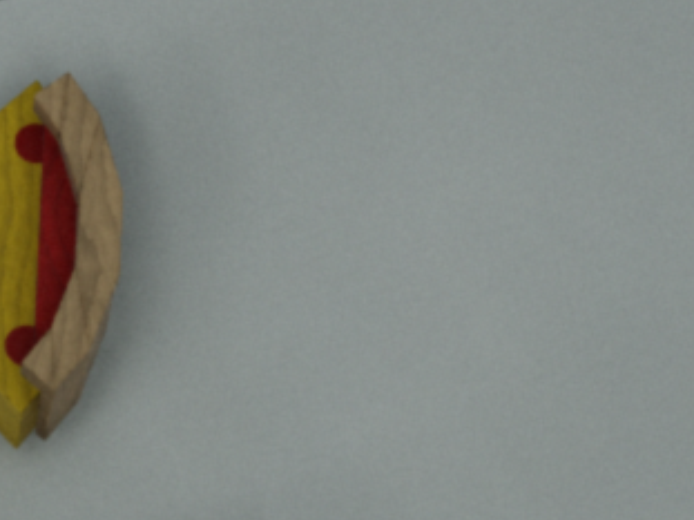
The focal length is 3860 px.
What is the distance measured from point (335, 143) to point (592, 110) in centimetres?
7.8

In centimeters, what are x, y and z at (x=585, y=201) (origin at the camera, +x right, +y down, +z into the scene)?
(7.0, -1.7, 114.0)

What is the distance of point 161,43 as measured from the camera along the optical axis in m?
1.14

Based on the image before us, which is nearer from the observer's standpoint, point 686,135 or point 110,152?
point 110,152

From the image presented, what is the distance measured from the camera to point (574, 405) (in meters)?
1.12

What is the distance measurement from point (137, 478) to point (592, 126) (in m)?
0.17

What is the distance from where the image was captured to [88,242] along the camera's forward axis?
3.487 ft

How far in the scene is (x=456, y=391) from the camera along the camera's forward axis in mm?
1115

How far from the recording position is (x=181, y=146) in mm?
1130

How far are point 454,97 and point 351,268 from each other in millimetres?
63

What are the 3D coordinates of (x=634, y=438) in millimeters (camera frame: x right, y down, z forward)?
(83, 52, 1117)

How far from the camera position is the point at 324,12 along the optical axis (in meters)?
1.15

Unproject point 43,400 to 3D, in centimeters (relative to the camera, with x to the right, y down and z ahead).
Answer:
(-8.4, 3.9, 106.3)

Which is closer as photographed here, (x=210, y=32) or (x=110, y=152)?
(x=110, y=152)

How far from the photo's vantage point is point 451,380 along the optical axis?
1116mm

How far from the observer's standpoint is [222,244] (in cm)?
112.2

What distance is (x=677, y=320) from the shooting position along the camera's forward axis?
1.13 m

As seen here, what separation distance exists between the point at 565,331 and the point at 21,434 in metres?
0.16

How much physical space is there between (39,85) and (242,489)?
0.13 metres

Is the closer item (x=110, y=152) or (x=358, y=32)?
(x=110, y=152)
